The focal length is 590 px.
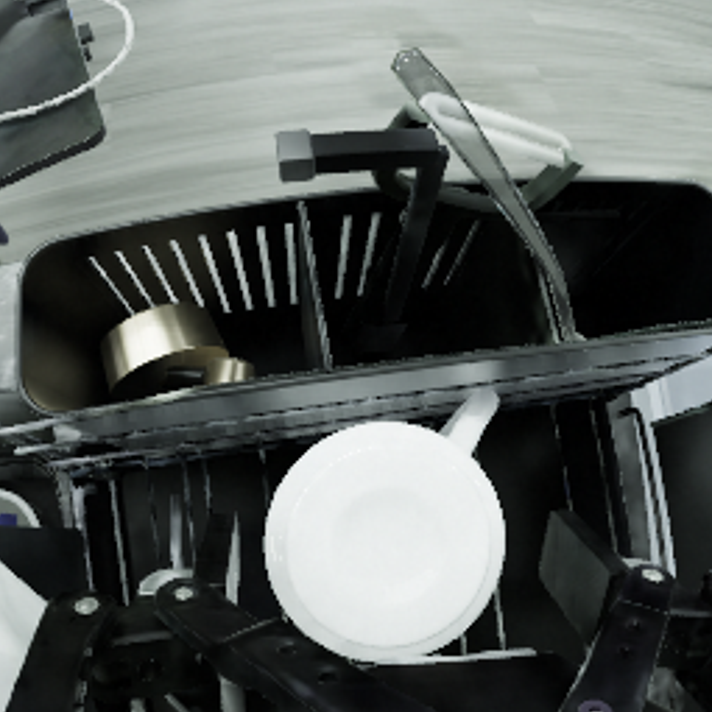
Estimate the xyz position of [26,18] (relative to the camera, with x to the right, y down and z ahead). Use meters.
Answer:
(-0.339, -0.382, 0.503)

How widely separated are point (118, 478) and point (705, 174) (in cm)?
185.0

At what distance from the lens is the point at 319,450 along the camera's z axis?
0.513 feet

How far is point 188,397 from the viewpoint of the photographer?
0.16m

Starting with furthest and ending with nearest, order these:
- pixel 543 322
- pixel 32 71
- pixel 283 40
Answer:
pixel 283 40 → pixel 32 71 → pixel 543 322

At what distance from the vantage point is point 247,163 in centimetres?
138.2

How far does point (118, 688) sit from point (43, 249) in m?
0.14

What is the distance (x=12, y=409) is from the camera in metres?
0.38

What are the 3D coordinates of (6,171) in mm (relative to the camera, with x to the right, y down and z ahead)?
(-300, -172, 443)

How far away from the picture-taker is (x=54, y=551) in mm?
193

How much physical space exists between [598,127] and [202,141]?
3.603 feet

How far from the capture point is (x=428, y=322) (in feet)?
0.97

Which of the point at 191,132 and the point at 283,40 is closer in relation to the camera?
the point at 191,132

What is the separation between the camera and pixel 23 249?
1.26m

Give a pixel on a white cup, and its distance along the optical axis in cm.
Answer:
(378, 540), 15.0 cm

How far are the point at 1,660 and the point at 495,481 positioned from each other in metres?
0.26

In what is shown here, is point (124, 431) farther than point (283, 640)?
Yes

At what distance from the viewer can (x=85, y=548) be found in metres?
0.23
